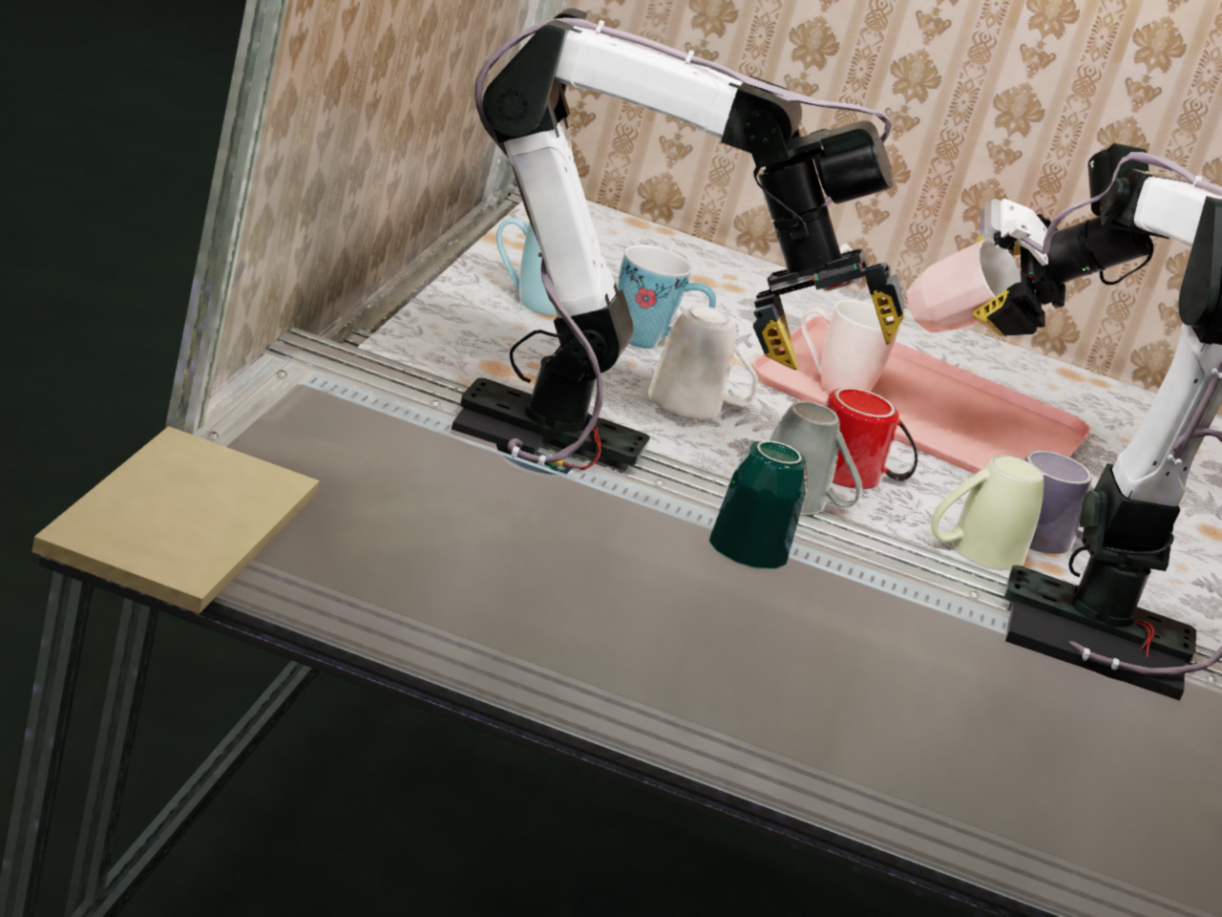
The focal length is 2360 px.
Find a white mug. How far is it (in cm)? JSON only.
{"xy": [696, 395], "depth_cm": 265.0}
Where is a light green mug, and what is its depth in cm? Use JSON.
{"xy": [984, 534], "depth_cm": 250.0}
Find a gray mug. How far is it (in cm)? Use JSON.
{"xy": [804, 430], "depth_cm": 248.1}
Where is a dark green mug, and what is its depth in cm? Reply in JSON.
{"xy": [765, 487], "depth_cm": 233.6}
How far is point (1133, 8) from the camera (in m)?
2.990
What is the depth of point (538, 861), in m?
3.185
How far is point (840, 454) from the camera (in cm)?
258.9
